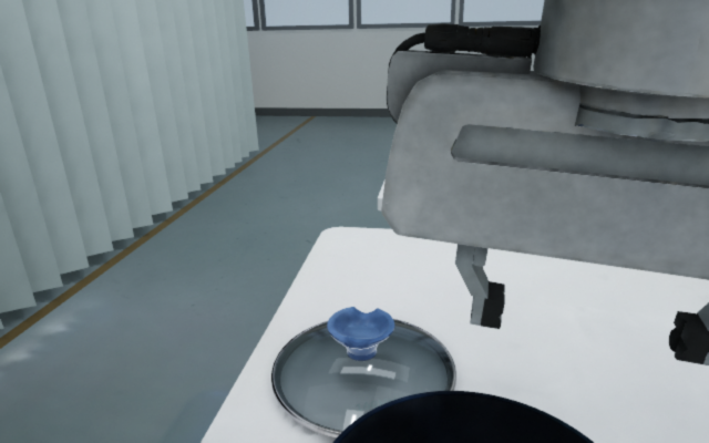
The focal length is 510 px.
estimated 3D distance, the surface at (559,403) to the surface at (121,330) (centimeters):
179.3
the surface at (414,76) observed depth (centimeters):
21.7
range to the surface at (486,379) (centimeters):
47.0
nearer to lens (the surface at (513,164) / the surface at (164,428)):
surface at (513,164)
